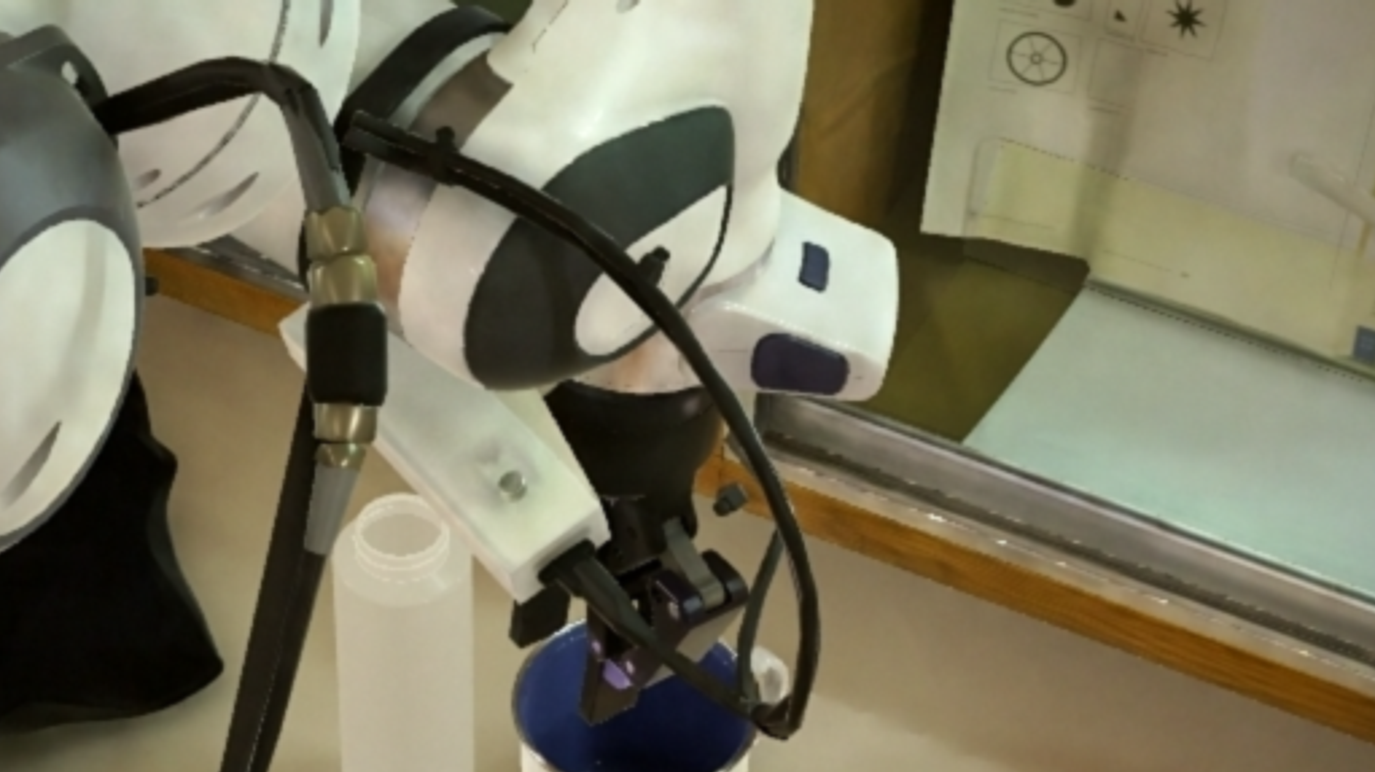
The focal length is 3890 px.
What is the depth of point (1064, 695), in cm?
162.5
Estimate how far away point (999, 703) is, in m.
1.622
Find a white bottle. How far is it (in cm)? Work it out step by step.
Pixel: (383, 751)
Endpoints: (339, 675), (473, 669)
Size in the image = sqrt((473 - 339)^2 + (675 - 669)^2) = 134 px
Physical size: about 5.2 cm
Depth = focal length * physical size / size in the image = 3890 * 5.2 / 134 = 151.0 cm
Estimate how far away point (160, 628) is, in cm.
159.5
